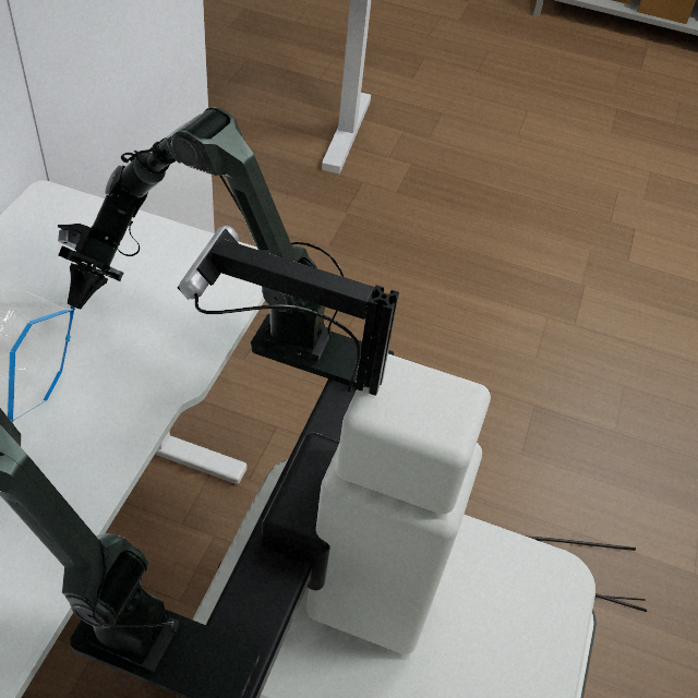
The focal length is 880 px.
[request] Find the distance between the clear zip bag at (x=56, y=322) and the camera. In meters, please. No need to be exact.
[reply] 1.6 m
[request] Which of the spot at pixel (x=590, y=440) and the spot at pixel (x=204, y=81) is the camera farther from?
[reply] The spot at pixel (x=590, y=440)
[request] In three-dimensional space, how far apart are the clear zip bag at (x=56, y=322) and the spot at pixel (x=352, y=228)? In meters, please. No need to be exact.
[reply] 1.6 m
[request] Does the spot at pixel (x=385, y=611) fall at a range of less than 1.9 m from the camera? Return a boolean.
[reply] True
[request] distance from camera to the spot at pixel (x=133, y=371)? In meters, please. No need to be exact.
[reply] 1.6 m
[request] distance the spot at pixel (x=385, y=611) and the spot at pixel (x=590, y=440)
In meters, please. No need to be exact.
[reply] 1.3 m
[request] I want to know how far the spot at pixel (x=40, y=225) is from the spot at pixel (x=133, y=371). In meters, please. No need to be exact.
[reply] 0.5 m
